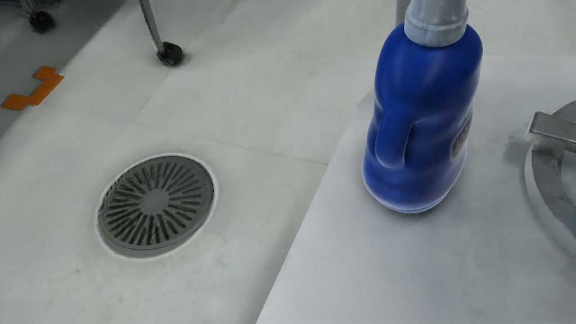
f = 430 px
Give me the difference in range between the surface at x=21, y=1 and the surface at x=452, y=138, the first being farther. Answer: approximately 98.1 centimetres
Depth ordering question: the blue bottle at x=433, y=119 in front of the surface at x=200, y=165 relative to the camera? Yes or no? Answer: yes
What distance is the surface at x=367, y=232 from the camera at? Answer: approximately 24.6 centimetres
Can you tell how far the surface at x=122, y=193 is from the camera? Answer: approximately 85.9 centimetres
